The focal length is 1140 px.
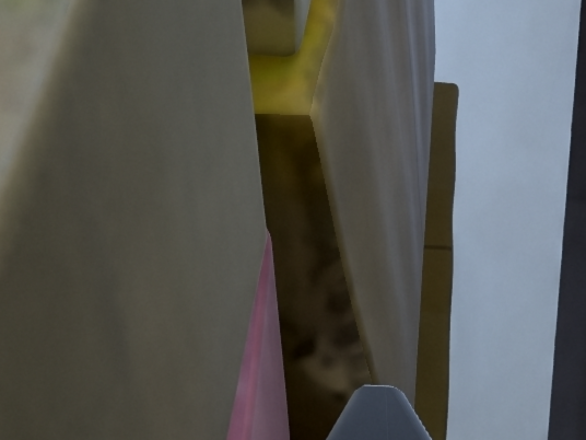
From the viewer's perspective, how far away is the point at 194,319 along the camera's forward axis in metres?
0.154

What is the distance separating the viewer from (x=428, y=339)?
38.8 centimetres

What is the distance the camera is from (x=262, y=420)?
0.217 metres

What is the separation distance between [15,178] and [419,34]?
0.937 feet

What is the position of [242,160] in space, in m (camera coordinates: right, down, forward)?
(-0.008, -0.009, 0.183)

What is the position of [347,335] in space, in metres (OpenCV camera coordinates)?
(0.012, 0.026, 0.259)

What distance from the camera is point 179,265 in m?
0.143

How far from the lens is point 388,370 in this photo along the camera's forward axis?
29.4cm

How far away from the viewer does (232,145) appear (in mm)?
173

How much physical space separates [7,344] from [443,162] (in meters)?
0.377

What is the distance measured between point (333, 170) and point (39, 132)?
0.138 m

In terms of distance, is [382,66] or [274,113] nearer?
[274,113]

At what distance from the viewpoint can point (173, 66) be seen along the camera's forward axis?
13.2 centimetres

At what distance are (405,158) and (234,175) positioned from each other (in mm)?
154

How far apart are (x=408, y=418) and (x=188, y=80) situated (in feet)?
0.188

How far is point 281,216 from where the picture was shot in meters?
0.228

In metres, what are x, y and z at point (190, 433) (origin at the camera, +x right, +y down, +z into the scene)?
(-0.014, 0.030, 0.158)

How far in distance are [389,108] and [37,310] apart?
20.7 cm

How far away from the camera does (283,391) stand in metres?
0.261
